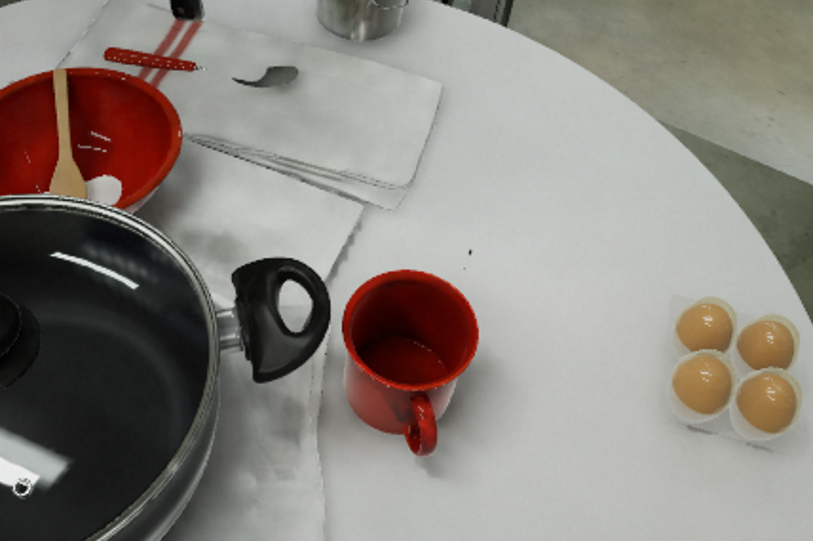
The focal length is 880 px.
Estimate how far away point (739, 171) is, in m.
1.854
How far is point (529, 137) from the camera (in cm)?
82.6
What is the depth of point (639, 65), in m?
2.040
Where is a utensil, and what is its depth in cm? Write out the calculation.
Position in the image: (109, 54)
Endpoints: (104, 53), (204, 69)
Size in pixels = √((204 − 104)² + (69 − 53)²) = 101 px
Physical size ≈ 9.1 cm
Distance from the camera = focal length × physical size / size in pixels = 880 × 9.1 / 101 = 79.3 cm
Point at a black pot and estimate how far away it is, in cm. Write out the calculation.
Position in the image: (274, 352)
Endpoints: (242, 351), (311, 268)
Size in pixels = √((311 − 242)² + (351 − 268)²) = 108 px
Physical size ≈ 6.5 cm
Distance from the camera = focal length × physical size / size in pixels = 880 × 6.5 / 108 = 53.0 cm
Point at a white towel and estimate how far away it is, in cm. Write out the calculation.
Position in the image: (335, 109)
Endpoints: (81, 36), (423, 149)
Size in pixels = √((423 − 81)² + (149 − 36)²) = 360 px
Physical size ≈ 33.5 cm
Distance from the camera = focal length × physical size / size in pixels = 880 × 33.5 / 360 = 81.9 cm
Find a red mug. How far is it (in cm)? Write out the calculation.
Position in the image: (392, 346)
Endpoints: (370, 426), (433, 274)
Size in pixels = √((433 − 370)² + (426 − 274)²) = 165 px
Physical size ≈ 11.2 cm
Distance from the camera = focal length × physical size / size in pixels = 880 × 11.2 / 165 = 59.7 cm
